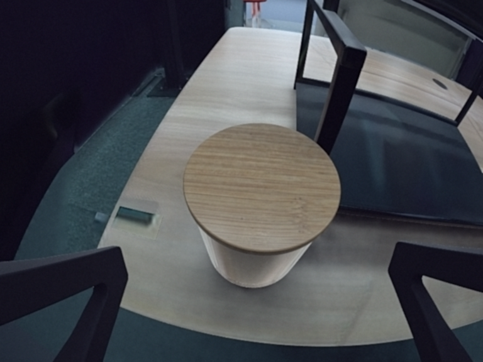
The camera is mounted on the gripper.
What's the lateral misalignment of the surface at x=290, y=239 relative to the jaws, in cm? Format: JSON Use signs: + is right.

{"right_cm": 0.9}

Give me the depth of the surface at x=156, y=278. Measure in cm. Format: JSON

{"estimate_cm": 14.7}

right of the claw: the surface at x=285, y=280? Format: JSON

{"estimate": true}

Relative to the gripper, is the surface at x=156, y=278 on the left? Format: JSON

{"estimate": true}

